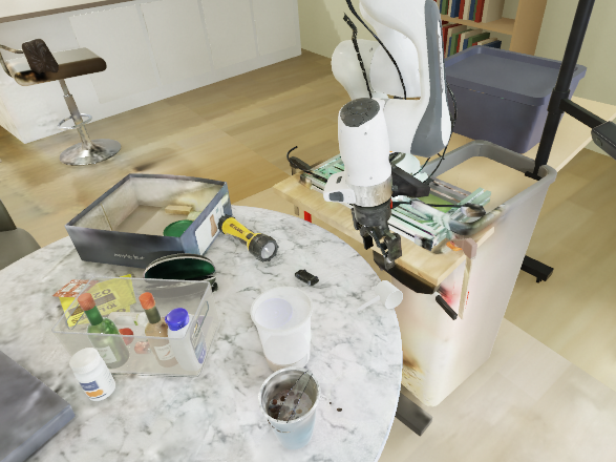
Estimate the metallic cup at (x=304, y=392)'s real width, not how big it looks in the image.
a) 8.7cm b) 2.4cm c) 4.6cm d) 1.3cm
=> a
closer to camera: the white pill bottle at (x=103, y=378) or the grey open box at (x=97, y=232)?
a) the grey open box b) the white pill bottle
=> b
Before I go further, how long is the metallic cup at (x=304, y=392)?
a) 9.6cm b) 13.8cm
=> b
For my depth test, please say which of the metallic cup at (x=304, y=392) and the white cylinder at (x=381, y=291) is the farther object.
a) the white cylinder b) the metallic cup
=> a
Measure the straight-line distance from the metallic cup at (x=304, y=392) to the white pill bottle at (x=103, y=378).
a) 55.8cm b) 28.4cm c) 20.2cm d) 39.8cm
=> d
